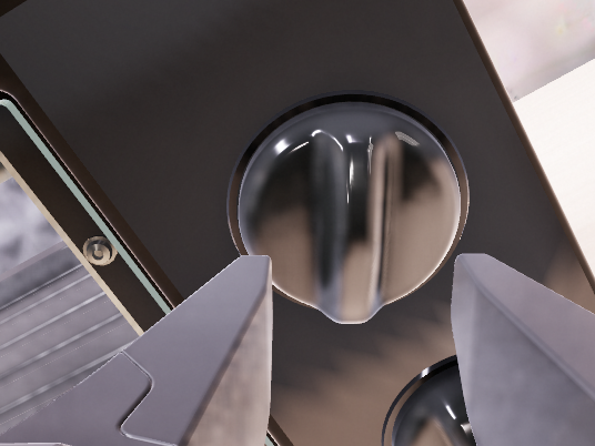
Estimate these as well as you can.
Estimate the distance that separates point (262, 362) and point (412, 395). I need it in cm. 6.5 cm
Which is nearer to the camera, would you say: point (333, 222) or point (262, 362)? point (262, 362)
In the actual world, point (291, 234) is how far from point (387, 255)? I need it in cm. 1.6 cm
How far away from the viewer does point (387, 255) sit? I need it in cm. 13.3 cm
